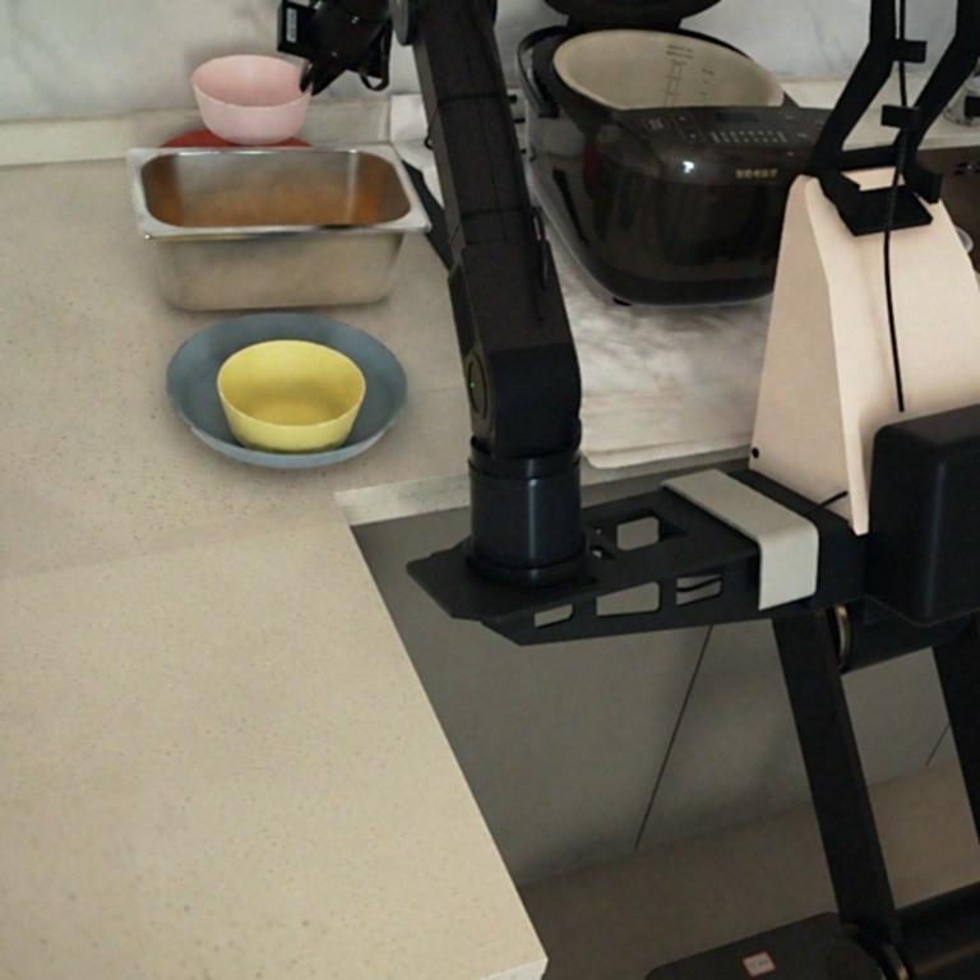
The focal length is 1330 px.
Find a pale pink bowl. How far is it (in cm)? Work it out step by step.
Pixel: (252, 110)
Edge pixels: (198, 100), (308, 100)
Span in the image = 308 - 198 = 110 px
Physical span ≈ 10.6 cm
Depth = focal length · physical span / span in the image = 1330 · 10.6 / 110 = 128.2 cm
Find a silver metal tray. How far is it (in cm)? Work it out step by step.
Pixel: (306, 234)
Edge pixels: (137, 229), (431, 225)
Span in the image = √((431 - 137)² + (229 - 225)²) = 294 px
Physical span ≈ 25.7 cm
Depth = focal length · physical span / span in the image = 1330 · 25.7 / 294 = 116.3 cm
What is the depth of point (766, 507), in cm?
101.6
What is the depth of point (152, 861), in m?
0.79
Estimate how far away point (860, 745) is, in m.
1.76
